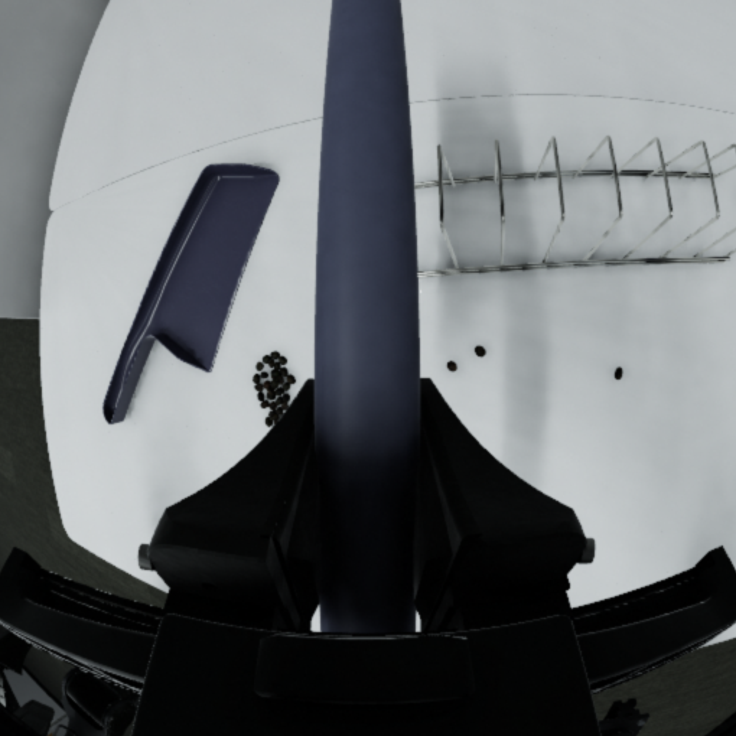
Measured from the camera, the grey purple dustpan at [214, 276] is 39 centimeters away.
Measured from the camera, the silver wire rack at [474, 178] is 30 centimeters away.
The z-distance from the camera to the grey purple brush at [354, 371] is 9 centimeters.
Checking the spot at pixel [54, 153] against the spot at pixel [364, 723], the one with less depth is the spot at pixel [364, 723].
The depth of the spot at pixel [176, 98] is 40 centimeters.
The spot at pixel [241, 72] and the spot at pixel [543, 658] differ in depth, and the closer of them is the spot at pixel [543, 658].
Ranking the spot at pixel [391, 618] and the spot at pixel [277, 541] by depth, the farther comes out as the spot at pixel [391, 618].
